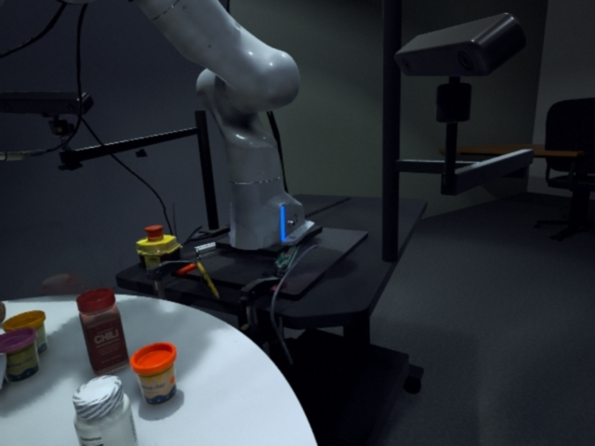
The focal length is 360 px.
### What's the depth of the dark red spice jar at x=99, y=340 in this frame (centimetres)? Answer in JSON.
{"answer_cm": 46.4}

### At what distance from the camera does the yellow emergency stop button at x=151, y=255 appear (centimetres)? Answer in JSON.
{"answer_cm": 79.3}

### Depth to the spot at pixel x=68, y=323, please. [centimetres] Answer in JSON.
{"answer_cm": 61.9}

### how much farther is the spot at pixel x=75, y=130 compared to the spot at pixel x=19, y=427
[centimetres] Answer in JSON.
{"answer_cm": 20.0}

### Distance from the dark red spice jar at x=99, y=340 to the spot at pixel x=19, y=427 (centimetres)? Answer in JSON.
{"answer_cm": 11.3}

